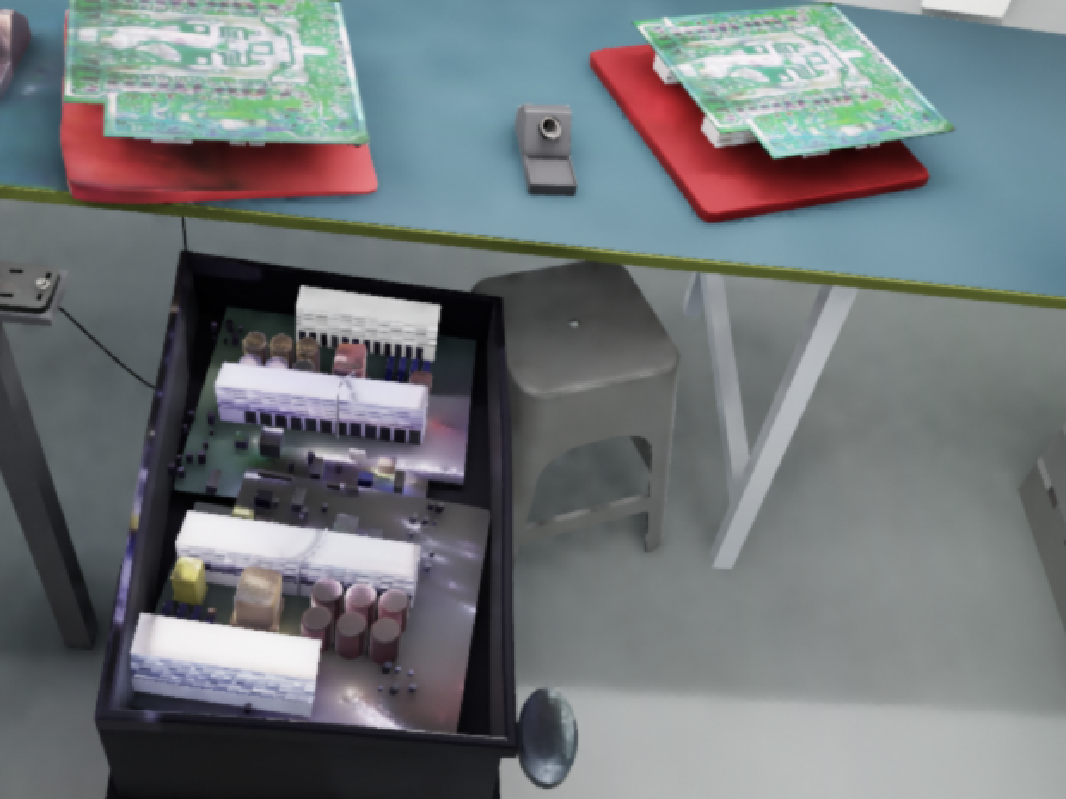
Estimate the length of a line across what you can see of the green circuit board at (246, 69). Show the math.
True size ≈ 35.9 cm
Opposite edges: (65, 57), (357, 77)
Apparent size = √((357 - 65)² + (77 - 57)²) = 293 px
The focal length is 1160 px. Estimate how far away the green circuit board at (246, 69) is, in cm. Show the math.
Distance = focal length · true size / apparent size = 1160 · 35.9 / 293 = 142.1 cm
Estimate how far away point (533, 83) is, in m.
1.725
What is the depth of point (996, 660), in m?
2.125
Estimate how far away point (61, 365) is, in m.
2.240
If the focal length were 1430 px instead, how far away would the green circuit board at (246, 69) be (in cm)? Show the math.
Distance = focal length · true size / apparent size = 1430 · 35.9 / 293 = 175.2 cm
